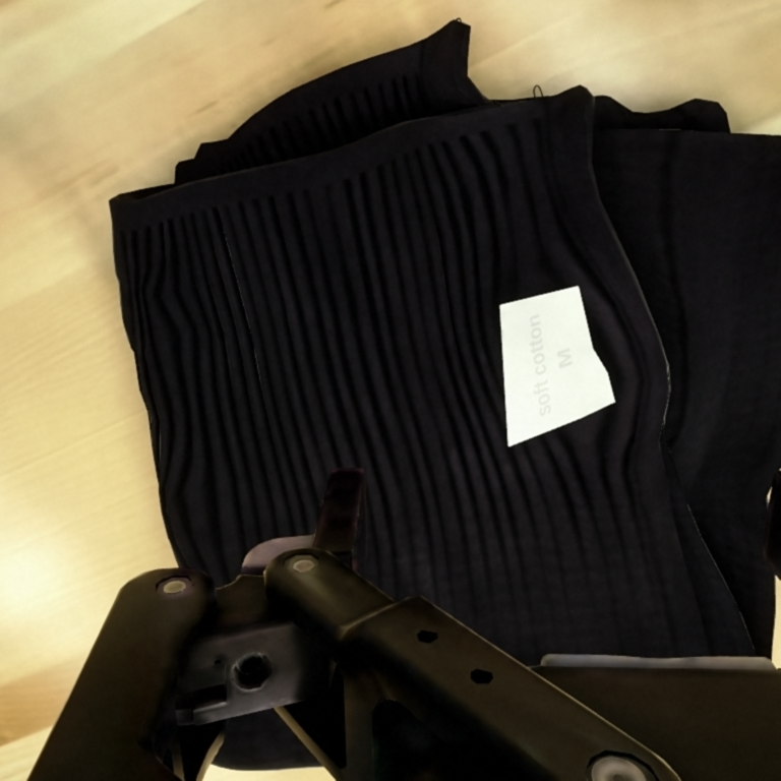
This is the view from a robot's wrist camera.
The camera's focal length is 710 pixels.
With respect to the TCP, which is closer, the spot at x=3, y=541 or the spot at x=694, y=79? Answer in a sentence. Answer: That's the spot at x=694, y=79.
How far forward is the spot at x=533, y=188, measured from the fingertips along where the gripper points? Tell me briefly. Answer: Something like 5.7 cm.
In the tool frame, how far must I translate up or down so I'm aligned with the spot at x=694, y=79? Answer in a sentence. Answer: Shift 9.6 cm up.
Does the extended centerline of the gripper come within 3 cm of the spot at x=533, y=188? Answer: no
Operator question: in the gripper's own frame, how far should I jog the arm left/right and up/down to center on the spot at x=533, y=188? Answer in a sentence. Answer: Shift 0.1 cm right and 6.5 cm up.
